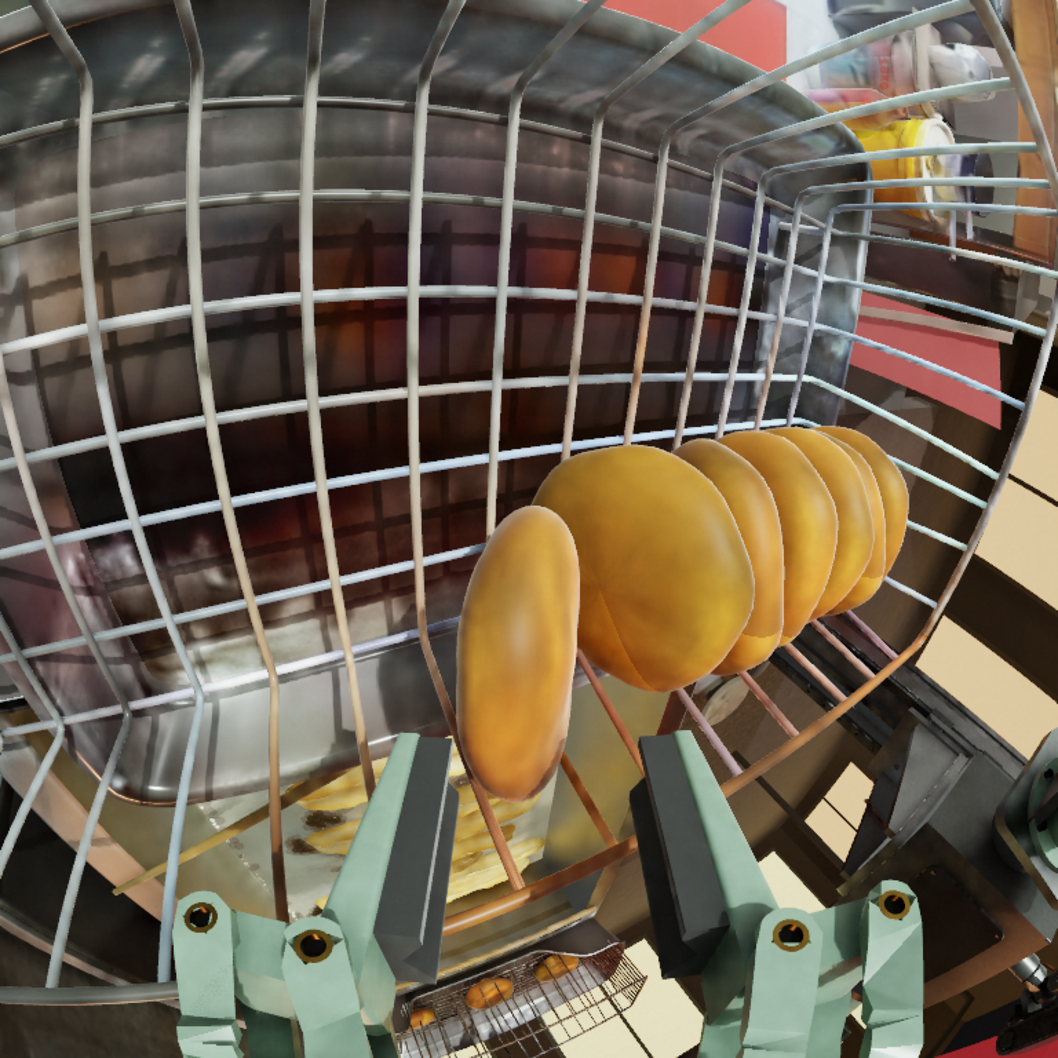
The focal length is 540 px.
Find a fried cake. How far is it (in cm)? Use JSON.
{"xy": [493, 667], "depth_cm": 11.7}
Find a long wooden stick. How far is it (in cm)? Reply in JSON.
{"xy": [214, 839], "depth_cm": 26.7}
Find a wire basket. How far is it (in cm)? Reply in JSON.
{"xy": [310, 374], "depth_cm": 12.8}
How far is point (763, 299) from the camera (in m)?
0.243
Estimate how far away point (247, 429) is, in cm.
16.3
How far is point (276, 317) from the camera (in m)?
0.150
